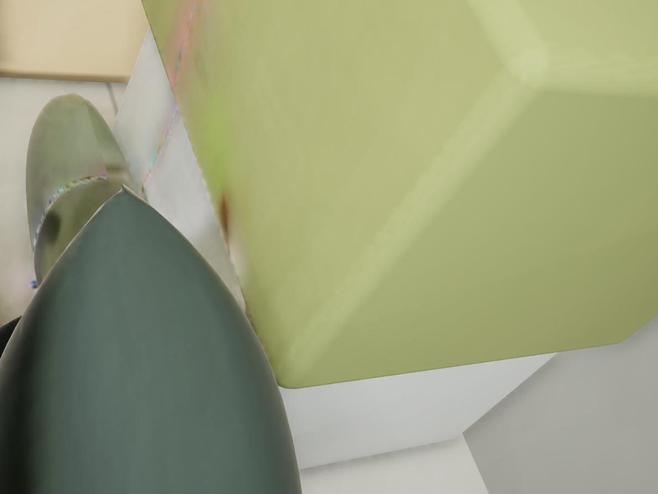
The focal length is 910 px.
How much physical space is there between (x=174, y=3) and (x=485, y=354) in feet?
0.928

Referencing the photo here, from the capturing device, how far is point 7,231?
0.702 metres

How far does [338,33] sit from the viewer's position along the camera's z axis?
0.402 meters

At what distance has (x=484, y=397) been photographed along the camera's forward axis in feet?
2.248

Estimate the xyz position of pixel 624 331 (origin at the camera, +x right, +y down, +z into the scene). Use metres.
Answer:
(0.189, 0.054, 0.582)

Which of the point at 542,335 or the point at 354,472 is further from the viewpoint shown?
the point at 354,472

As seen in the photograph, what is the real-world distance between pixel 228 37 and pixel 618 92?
0.770 ft

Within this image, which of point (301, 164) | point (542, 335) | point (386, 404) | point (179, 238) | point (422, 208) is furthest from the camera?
point (386, 404)

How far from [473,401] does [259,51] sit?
1.123 feet

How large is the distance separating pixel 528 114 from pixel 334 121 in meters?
0.108

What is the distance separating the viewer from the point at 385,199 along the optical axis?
37.7 centimetres

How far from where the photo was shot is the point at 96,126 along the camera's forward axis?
0.639 m

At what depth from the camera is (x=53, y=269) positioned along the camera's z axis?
38.4cm

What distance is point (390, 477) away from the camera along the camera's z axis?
0.718m

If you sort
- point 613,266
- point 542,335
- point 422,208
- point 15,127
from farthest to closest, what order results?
point 15,127, point 542,335, point 613,266, point 422,208

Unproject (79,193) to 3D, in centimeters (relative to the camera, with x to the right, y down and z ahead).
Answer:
(-16.6, -3.5, 60.2)

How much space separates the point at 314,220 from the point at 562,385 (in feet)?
1.081

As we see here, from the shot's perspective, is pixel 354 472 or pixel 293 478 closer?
pixel 293 478

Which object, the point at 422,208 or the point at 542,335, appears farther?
the point at 542,335

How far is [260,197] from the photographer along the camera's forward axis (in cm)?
47.0

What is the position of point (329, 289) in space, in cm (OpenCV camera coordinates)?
(0.0, 1.9, 41.7)

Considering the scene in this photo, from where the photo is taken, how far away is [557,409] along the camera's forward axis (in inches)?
26.79

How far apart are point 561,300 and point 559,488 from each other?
246 millimetres
